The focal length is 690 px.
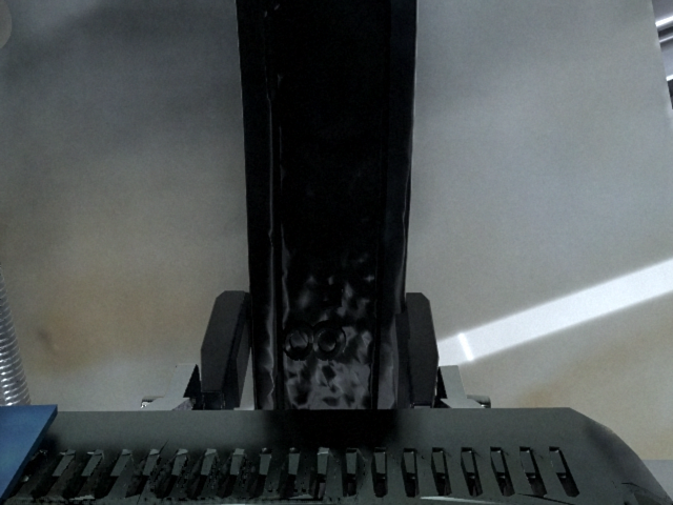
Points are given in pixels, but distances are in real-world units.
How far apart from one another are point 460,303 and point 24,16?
176 mm

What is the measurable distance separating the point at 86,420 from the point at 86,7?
0.567ft

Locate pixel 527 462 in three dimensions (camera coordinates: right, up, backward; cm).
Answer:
(1.9, -2.1, -7.0)

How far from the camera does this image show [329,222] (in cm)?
19.8

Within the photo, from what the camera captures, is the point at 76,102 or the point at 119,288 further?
the point at 119,288

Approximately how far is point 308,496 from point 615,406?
242 millimetres

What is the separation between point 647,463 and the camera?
13.2 cm

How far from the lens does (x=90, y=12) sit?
216 mm

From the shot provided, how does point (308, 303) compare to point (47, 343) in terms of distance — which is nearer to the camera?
point (308, 303)

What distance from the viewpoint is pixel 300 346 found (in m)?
0.214

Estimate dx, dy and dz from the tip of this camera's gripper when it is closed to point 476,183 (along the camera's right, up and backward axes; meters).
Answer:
(0.051, 0.045, -0.015)

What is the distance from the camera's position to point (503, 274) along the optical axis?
9.93 inches

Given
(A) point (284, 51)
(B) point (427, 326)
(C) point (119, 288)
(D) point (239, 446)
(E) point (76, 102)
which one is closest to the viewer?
(D) point (239, 446)

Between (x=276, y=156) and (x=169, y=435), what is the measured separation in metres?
0.119

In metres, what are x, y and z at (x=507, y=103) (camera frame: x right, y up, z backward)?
(0.056, 0.049, -0.227)

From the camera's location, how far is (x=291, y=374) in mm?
218

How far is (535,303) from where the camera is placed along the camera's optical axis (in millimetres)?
257

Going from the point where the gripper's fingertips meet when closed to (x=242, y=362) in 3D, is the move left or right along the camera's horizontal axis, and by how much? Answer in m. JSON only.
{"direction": "left", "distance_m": 0.024}

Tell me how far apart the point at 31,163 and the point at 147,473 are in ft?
0.635

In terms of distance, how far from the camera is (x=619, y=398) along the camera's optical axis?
0.898ft

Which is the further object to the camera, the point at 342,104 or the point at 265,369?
the point at 265,369

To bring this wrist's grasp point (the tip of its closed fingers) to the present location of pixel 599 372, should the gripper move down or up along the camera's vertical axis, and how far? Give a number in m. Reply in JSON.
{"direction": "down", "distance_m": 0.026}

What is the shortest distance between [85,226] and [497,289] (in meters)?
0.150

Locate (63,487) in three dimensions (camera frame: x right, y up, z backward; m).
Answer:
(-0.026, -0.023, -0.067)

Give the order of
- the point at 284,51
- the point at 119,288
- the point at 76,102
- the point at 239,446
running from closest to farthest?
the point at 239,446 → the point at 284,51 → the point at 76,102 → the point at 119,288

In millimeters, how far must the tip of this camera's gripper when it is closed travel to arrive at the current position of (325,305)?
17

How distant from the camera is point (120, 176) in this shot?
238 millimetres
